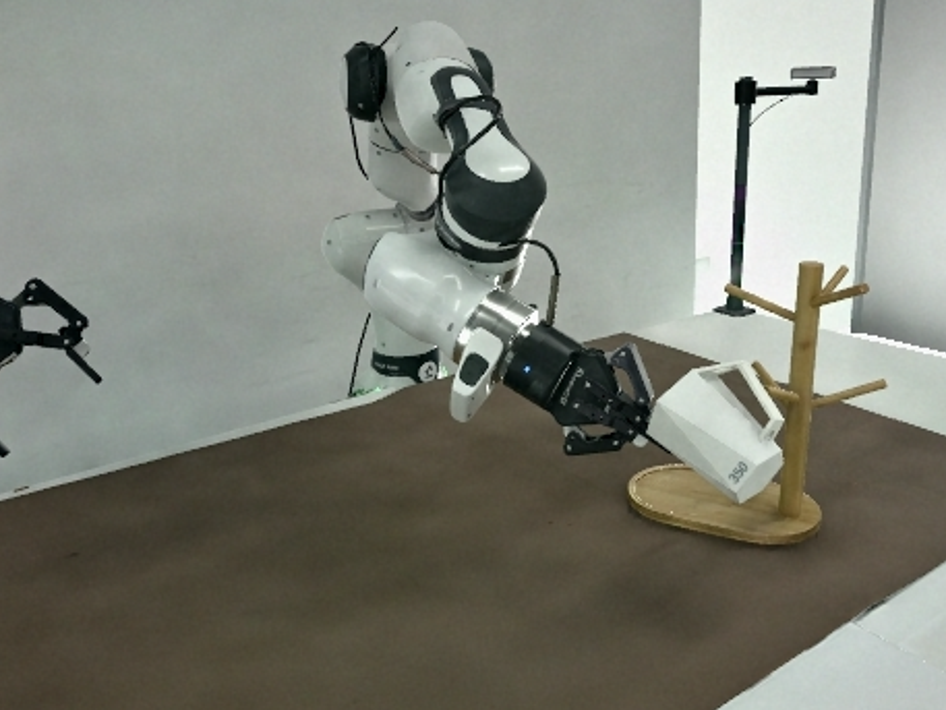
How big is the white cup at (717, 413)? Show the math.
Real size ≈ 11.6 cm
Edges: (677, 382), (782, 463)
Size in the image = √((782 - 677)² + (463 - 382)²) = 133 px
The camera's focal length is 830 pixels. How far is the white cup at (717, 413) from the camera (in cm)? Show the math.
Distance = focal length × real size / size in the image = 830 × 11.6 / 133 = 72.4 cm
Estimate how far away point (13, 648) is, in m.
0.76
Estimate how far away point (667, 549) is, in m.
0.88
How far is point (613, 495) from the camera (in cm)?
98.8
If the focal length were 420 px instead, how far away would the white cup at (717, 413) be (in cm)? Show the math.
Distance = focal length × real size / size in the image = 420 × 11.6 / 133 = 36.6 cm
